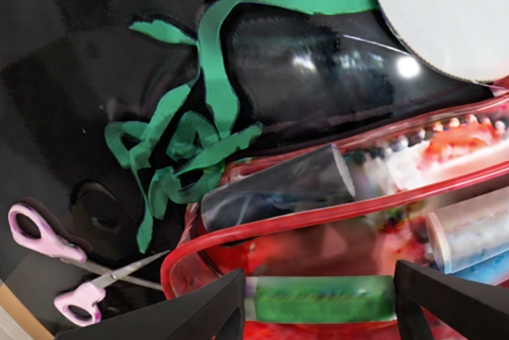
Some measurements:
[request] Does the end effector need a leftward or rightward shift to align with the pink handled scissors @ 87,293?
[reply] left
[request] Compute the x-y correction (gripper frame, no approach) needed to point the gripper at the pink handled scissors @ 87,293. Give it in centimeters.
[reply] left 11.7 centimeters and down 3.2 centimeters
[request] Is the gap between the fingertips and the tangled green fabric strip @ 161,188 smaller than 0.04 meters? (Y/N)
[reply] N
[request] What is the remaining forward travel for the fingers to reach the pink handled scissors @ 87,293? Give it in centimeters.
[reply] 2.1 centimeters
